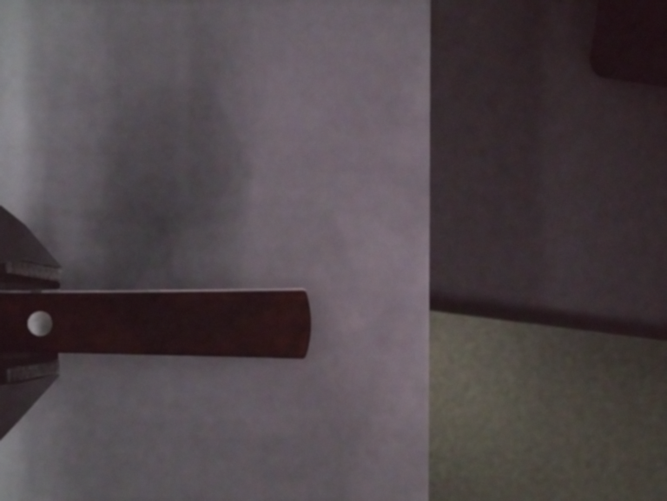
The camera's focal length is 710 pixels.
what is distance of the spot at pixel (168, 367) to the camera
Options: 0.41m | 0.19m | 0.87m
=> 0.19m
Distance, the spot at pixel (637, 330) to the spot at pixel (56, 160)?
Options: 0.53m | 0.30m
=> 0.53m
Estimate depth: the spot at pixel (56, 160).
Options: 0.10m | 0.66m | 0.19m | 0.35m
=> 0.19m
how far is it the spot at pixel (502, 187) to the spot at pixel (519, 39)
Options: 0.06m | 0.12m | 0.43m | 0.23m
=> 0.12m
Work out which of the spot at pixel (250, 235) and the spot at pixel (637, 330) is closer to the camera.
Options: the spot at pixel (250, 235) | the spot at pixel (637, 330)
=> the spot at pixel (250, 235)
